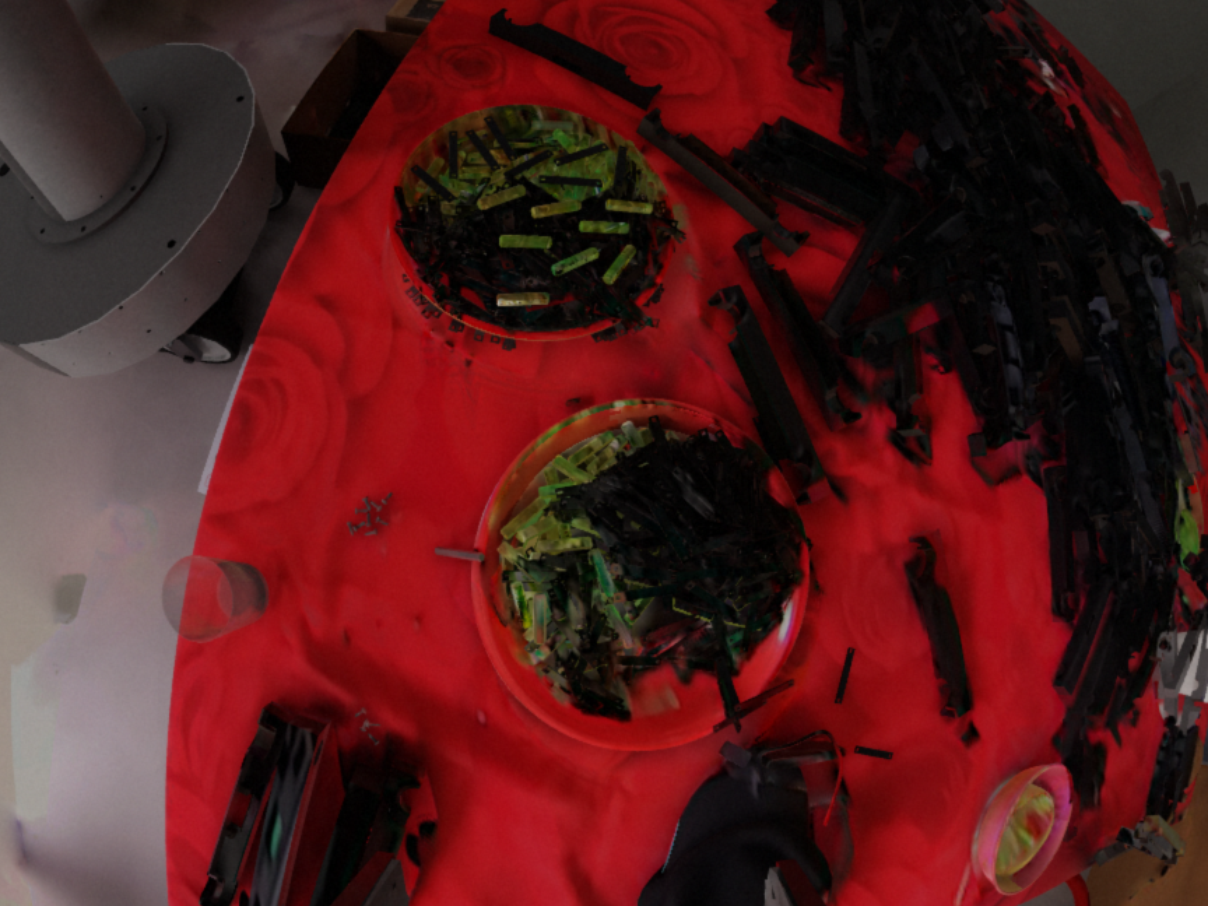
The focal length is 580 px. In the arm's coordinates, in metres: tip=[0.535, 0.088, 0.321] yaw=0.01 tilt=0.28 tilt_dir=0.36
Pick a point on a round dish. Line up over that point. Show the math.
Round dish: at (673, 572)
Where the gripper would land: (493, 670)
Error right in the picture ≈ 0.126 m
Error up in the picture ≈ 0.074 m
Picture right, in the arm's axes = (cos(yaw), sin(yaw)) = (cos(0.01), sin(0.01)) = (1.000, 0.010)
Picture up, in the arm's axes = (-sin(yaw), cos(yaw)) = (-0.010, 1.000)
Move = error right * picture right + error up * picture up = 0.126 * (1.000, 0.010) + 0.074 * (-0.010, 1.000) = (0.125, 0.075) m
Target = tip + move = (0.535, 0.088) + (0.125, 0.075) = (0.660, 0.163) m
Distance to move = sqrt(0.125^2 + 0.075^2) = 0.146 m
Lined up before moving (within 0.02 m)? 0.146 >= 0.02, so no
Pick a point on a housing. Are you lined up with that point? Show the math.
Housing: at (263, 745)
Where the gripper would land: (493, 670)
Error right in the picture ≈ -0.176 m
Error up in the picture ≈ -0.060 m
Picture right, in the arm's axes = (cos(yaw), sin(yaw)) = (cos(0.01), sin(0.01)) = (1.000, 0.010)
Picture up, in the arm's axes = (-sin(yaw), cos(yaw)) = (-0.010, 1.000)
Move = error right * picture right + error up * picture up = -0.176 * (1.000, 0.010) + (-0.060) * (-0.010, 1.000) = (-0.175, -0.062) m
Target = tip + move = (0.535, 0.088) + (-0.175, -0.062) = (0.360, 0.026) m
Distance to move = sqrt((-0.175)^2 + (-0.062)^2) = 0.186 m
Lined up (within 0.02 m)? 0.186 >= 0.02, so no
